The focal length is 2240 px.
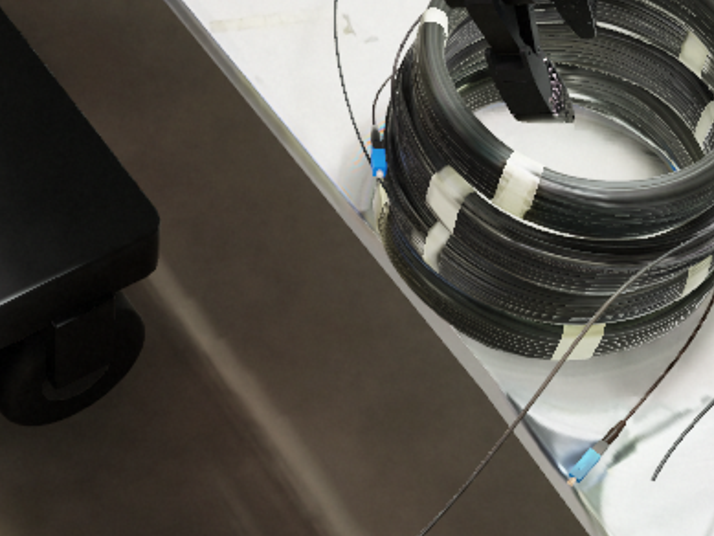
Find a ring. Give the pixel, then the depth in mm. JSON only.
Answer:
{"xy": [459, 149], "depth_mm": 1473}

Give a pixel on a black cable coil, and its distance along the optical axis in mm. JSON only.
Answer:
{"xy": [568, 309], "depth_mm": 1527}

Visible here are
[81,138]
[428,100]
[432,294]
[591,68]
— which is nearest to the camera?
[428,100]

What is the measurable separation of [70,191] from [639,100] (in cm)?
68.3

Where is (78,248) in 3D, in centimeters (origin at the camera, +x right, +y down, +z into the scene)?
(-26.5, -1.8, 212.8)

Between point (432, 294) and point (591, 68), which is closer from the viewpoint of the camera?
point (432, 294)

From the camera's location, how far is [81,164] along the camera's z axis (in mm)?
2187

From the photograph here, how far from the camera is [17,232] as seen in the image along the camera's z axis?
2.132 metres

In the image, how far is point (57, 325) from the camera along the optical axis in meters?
2.154

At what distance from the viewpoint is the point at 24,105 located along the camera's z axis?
2.223 metres

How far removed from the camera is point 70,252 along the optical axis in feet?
6.971

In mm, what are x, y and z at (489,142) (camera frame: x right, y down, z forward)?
(86, -82, 1457)

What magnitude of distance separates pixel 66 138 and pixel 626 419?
832 millimetres

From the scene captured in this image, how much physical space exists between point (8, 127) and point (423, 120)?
798 millimetres

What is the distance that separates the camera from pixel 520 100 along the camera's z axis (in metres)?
1.329

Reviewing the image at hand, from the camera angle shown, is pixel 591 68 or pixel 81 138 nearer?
pixel 591 68

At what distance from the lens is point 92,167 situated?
86.06 inches

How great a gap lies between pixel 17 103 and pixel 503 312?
0.825 metres

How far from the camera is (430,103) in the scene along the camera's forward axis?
148.6 cm
